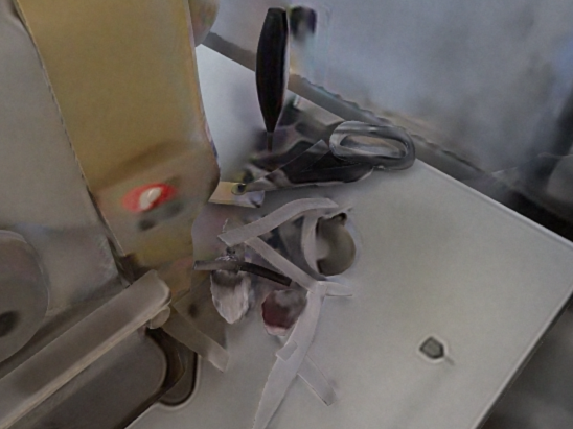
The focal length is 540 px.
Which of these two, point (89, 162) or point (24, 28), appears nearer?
point (24, 28)

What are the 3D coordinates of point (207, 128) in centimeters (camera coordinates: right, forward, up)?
(-3.3, 22.5, 3.6)

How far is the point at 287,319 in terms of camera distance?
276 millimetres

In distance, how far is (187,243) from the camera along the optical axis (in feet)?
0.809

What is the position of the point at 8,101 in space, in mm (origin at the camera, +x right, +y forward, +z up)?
(-81, 153, 33)

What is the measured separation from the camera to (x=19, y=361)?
0.214m

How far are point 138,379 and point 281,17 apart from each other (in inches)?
8.50

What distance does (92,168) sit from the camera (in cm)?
18.6

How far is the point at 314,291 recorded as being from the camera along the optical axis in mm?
285

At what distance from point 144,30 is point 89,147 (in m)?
0.043

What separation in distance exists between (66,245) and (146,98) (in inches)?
2.49

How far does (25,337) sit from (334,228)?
0.608ft

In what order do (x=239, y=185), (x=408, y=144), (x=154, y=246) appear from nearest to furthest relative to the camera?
(x=154, y=246) < (x=239, y=185) < (x=408, y=144)

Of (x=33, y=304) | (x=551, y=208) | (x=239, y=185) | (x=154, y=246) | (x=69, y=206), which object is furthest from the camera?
(x=551, y=208)

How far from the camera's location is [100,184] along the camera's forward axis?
0.629ft

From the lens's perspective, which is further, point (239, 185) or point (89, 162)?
point (239, 185)

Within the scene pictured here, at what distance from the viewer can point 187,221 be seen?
23.6cm

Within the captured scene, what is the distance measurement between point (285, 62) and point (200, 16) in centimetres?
13.3

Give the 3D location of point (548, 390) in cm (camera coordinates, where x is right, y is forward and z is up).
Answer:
(16.9, 35.3, -11.4)

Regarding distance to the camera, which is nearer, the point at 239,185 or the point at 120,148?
the point at 120,148

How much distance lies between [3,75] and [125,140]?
5.1 centimetres

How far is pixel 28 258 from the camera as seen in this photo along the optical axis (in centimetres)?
16.9

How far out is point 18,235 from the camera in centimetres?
17.2
